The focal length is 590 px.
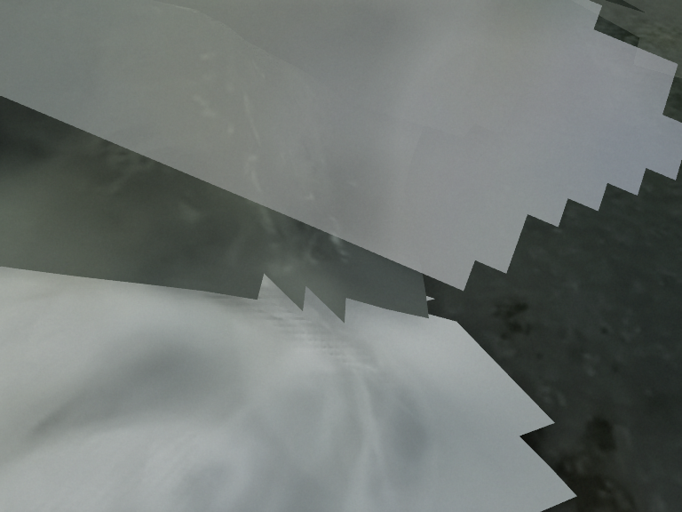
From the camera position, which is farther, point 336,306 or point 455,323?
point 455,323

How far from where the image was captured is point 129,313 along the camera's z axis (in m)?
0.164

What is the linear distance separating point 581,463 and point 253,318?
10.4 cm

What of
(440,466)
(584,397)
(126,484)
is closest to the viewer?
(126,484)

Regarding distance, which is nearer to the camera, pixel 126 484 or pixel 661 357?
pixel 126 484

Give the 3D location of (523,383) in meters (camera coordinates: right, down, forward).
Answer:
(0.058, 0.040, 0.187)

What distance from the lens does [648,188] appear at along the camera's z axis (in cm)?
23.9

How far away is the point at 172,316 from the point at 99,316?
2.1cm

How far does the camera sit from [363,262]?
0.616 feet

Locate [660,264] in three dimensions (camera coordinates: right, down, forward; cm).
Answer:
(11.7, 0.3, 21.6)

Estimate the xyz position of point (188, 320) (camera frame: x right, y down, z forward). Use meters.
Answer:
(-0.042, 0.018, 0.162)

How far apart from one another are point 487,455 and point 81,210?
0.142 meters

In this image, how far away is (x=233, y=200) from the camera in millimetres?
185

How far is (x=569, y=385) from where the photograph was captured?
0.186m

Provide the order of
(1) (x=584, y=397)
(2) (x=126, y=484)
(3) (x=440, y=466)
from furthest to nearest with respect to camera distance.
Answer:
(1) (x=584, y=397) > (3) (x=440, y=466) > (2) (x=126, y=484)

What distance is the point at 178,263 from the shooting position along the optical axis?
17.1 cm

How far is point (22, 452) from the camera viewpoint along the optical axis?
0.458ft

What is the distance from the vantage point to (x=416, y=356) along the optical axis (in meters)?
0.188

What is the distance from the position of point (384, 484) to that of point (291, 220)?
84 millimetres

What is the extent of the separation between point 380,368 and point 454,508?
0.044 metres

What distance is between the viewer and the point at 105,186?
18.4cm

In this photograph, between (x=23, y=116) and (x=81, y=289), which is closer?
(x=81, y=289)

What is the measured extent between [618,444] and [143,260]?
0.151m
